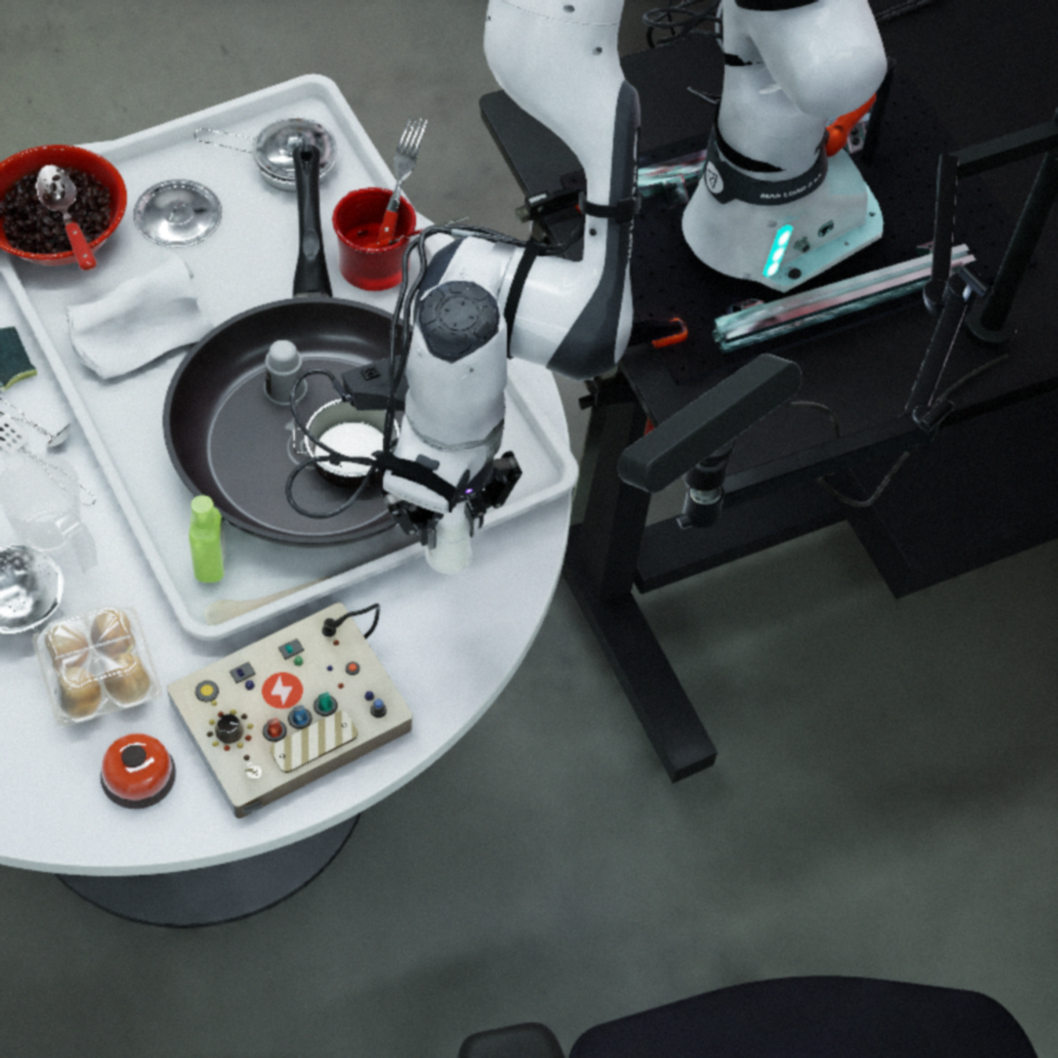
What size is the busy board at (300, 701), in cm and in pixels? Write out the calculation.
Real size ≈ 19.8 cm
Edge pixels: (198, 754), (379, 661)
Apparent size = sqrt((379 - 198)^2 + (754 - 661)^2) = 203 px
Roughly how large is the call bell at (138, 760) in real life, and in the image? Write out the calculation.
Real size ≈ 7.2 cm
Edge pixels: (138, 732), (138, 808)
Apparent size = 808 - 732 = 76 px
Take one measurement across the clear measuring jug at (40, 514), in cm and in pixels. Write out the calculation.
Real size ≈ 7.1 cm
Edge pixels: (9, 522), (81, 505)
Apparent size = sqrt((81 - 9)^2 + (522 - 505)^2) = 74 px
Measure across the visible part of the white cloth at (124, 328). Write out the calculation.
Real size ≈ 14.3 cm
Edge pixels: (77, 356), (192, 288)
Apparent size = sqrt((192 - 77)^2 + (356 - 288)^2) = 134 px
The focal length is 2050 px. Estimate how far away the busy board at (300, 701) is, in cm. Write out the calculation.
Distance from the camera = focal length * real size / apparent size = 2050 * 19.8 / 203 = 200.0 cm
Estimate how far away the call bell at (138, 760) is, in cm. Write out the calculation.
Distance from the camera = focal length * real size / apparent size = 2050 * 7.2 / 76 = 194.2 cm
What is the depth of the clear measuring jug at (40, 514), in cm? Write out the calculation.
Distance from the camera = focal length * real size / apparent size = 2050 * 7.1 / 74 = 196.7 cm
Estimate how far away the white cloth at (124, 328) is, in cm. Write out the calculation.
Distance from the camera = focal length * real size / apparent size = 2050 * 14.3 / 134 = 218.8 cm
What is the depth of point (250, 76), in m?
3.448
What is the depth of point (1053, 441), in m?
2.880
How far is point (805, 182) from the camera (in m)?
2.138
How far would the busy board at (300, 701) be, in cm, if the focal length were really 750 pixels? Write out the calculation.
Distance from the camera = focal length * real size / apparent size = 750 * 19.8 / 203 = 73.2 cm
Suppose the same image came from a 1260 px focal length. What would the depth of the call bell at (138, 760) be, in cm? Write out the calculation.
Distance from the camera = focal length * real size / apparent size = 1260 * 7.2 / 76 = 119.4 cm
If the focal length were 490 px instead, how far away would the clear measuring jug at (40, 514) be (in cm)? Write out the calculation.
Distance from the camera = focal length * real size / apparent size = 490 * 7.1 / 74 = 47.0 cm
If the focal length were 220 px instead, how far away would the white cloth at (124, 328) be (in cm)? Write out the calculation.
Distance from the camera = focal length * real size / apparent size = 220 * 14.3 / 134 = 23.5 cm
